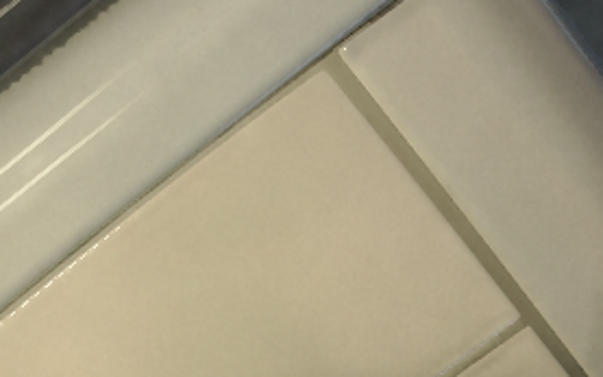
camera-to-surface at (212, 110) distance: 284 mm
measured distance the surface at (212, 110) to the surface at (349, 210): 40 mm
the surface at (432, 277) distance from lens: 299 mm
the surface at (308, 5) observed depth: 281 mm
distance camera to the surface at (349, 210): 293 mm
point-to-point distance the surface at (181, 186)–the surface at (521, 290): 84 mm
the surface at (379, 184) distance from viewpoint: 293 mm
